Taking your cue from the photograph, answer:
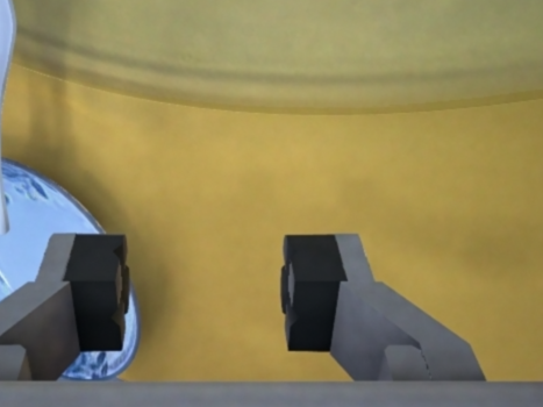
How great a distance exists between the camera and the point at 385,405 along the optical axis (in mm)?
85

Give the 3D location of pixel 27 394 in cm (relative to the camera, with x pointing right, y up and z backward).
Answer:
(-3.1, -2.5, -8.2)

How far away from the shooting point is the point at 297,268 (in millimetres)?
122

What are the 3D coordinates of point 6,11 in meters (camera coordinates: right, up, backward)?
(-0.114, 0.083, -0.276)

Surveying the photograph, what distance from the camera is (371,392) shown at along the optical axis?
8.7 cm

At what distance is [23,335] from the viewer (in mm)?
106

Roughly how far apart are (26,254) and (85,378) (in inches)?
3.58

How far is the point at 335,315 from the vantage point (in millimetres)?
124

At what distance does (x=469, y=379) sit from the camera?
0.328ft

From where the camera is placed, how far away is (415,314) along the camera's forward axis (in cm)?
11.2

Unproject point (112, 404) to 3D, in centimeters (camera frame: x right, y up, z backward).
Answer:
(-2.0, -2.5, -8.2)

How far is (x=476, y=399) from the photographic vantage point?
8.7cm

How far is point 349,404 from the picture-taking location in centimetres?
8.5
